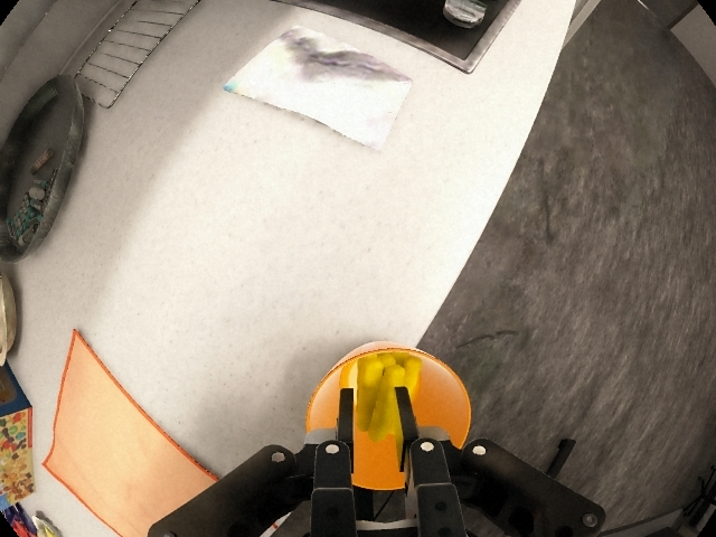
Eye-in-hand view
Question: Quick one: depth of pixel column 345, row 37? A rough figure will do.
Answer: 8 in

Question: If I'm looking through this camera, how far away is the peach towel located at column 91, row 431? A rough figure will do.
Answer: 8 in

Question: closest to cam between the yellow fry located at column 380, row 417 and the white paper located at column 333, row 78?
Answer: The yellow fry

